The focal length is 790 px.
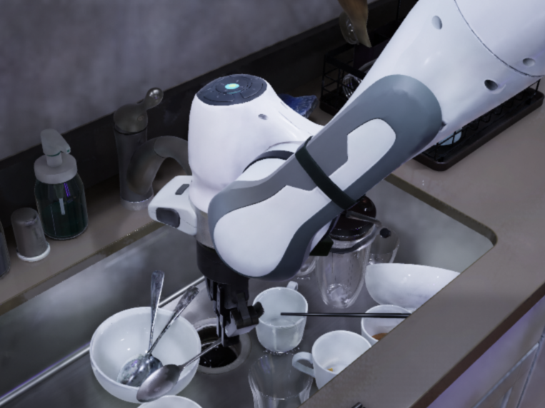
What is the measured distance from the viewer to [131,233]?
3.875 feet

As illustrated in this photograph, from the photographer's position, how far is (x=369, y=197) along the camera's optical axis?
1391 millimetres

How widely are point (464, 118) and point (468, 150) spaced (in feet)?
2.62

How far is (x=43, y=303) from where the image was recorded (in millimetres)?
1134

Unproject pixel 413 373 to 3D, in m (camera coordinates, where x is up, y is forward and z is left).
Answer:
(-0.214, 0.989, -0.177)

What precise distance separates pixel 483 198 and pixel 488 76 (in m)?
0.74

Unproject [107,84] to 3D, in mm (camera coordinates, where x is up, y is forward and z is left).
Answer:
(185, 1217, 256)

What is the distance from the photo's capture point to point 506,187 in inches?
51.46

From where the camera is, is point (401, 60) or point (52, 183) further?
point (52, 183)

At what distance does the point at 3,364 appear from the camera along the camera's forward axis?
1.13 m

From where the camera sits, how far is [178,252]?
130.4cm

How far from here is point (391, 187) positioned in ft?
4.41

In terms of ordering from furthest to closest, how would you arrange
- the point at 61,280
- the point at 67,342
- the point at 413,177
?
the point at 413,177, the point at 67,342, the point at 61,280

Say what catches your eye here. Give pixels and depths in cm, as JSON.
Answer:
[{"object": "soap dispenser", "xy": [64, 210], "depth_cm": 112.6}, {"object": "metal spoon", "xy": [165, 377], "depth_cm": 99.2}, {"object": "faucet handle", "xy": [129, 122], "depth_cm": 112.4}]

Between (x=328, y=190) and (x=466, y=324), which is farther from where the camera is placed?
(x=466, y=324)

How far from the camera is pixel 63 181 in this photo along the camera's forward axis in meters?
1.11

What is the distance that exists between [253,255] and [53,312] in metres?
0.58

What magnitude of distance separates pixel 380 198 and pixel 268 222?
737 millimetres
